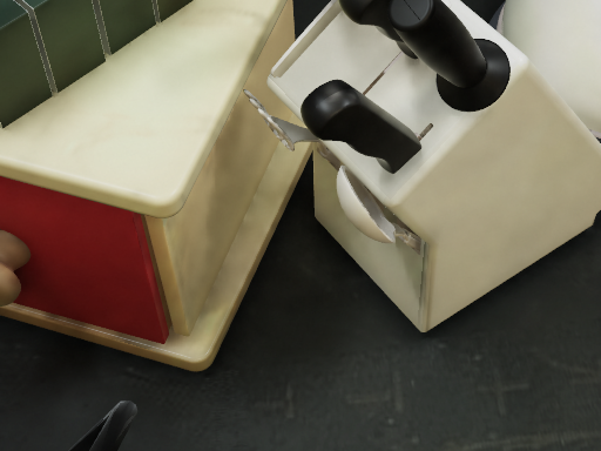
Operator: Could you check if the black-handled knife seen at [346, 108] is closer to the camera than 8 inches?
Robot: no
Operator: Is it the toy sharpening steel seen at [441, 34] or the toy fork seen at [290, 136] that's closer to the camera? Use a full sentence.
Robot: Of the toy sharpening steel seen at [441, 34] and the toy fork seen at [290, 136], the shallower in depth is the toy sharpening steel.
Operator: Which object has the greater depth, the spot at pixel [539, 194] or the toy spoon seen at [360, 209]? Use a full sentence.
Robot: Out of the spot at pixel [539, 194] and the toy spoon seen at [360, 209], the one further from the camera is the spot at pixel [539, 194].
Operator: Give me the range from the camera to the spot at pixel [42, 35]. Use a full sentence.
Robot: Relative to the camera, the spot at pixel [42, 35] sits at a depth of 14.3 inches.
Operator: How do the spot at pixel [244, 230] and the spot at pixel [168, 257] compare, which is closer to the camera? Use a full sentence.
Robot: Of the spot at pixel [244, 230] and the spot at pixel [168, 257], the shallower in depth is the spot at pixel [168, 257].
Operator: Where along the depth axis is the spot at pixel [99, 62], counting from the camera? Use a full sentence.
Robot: From the lens, the spot at pixel [99, 62] is about 15.4 inches away.
